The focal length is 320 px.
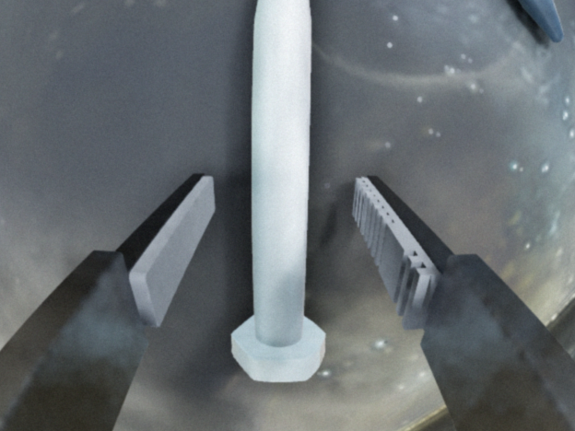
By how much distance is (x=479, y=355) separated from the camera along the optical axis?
0.034m

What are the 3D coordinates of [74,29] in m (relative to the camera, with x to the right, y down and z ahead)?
(-0.084, -0.072, 0.092)

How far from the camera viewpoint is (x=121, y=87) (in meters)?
0.100

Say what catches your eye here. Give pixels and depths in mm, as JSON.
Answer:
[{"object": "off-white hex bolt", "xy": [287, 32], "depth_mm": 80}]

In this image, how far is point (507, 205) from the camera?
0.378 ft

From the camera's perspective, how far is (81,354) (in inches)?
1.23

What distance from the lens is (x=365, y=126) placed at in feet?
0.348

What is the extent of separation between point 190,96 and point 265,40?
0.035 meters

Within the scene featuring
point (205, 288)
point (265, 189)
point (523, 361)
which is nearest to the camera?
point (523, 361)

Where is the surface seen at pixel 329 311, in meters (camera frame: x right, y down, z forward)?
(0.017, 0.040, 0.128)

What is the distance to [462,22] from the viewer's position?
93 mm

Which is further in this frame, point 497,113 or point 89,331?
point 497,113

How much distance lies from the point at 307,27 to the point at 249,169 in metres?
0.051

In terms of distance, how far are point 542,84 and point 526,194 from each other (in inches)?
1.95

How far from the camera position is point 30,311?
130 mm

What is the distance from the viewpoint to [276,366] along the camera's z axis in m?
0.098

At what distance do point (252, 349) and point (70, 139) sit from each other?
0.346 feet

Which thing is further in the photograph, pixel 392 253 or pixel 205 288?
pixel 205 288
